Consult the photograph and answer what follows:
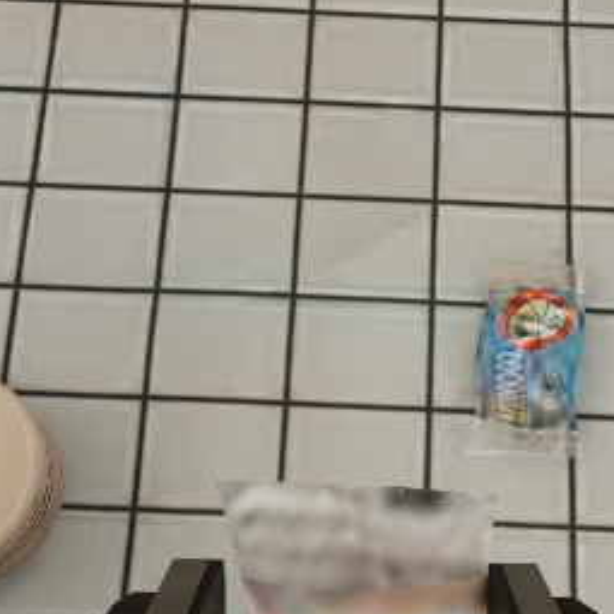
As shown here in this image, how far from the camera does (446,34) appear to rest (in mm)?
421

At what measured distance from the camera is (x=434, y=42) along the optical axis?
420mm

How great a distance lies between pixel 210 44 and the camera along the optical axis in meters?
0.422

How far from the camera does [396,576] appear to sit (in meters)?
0.151

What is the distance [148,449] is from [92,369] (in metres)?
0.034

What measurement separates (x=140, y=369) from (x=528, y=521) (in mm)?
138

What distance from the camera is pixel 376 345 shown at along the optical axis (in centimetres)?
37.5

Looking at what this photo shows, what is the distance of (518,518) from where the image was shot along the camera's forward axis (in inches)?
13.78

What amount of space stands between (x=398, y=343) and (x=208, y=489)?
0.081 meters

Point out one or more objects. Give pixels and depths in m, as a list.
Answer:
- blue wrapped candy (540, 362): 0.362 m

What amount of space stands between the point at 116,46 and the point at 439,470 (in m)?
0.198

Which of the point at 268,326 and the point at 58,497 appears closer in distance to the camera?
the point at 58,497

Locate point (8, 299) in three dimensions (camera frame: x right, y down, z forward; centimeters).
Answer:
(-10.1, -0.2, 38.5)

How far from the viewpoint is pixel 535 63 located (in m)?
0.415

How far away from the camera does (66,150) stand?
0.407 meters

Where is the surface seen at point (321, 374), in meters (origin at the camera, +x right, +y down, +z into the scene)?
(0.005, 0.023, 0.371)
